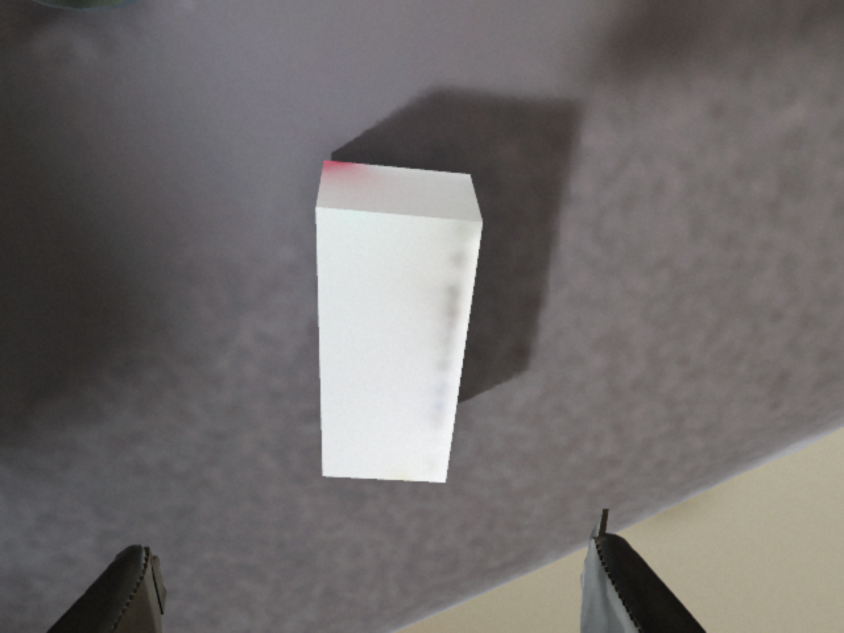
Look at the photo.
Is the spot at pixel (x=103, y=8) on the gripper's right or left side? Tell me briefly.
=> Left, judging by the image.
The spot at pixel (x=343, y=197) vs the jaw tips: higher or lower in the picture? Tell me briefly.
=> In the picture, the spot at pixel (x=343, y=197) appears higher than the jaw tips.
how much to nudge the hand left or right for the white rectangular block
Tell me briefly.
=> 3 mm right.
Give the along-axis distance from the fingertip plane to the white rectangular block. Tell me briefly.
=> Looks like 56 mm.
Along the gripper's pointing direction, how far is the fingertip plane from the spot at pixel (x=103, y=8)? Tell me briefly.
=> Still 75 mm.
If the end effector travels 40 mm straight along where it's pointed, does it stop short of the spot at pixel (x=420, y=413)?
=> Yes.
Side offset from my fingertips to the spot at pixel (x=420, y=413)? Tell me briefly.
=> For the spot at pixel (x=420, y=413): 7 mm right.
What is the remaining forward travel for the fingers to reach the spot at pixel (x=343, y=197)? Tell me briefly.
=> 62 mm.
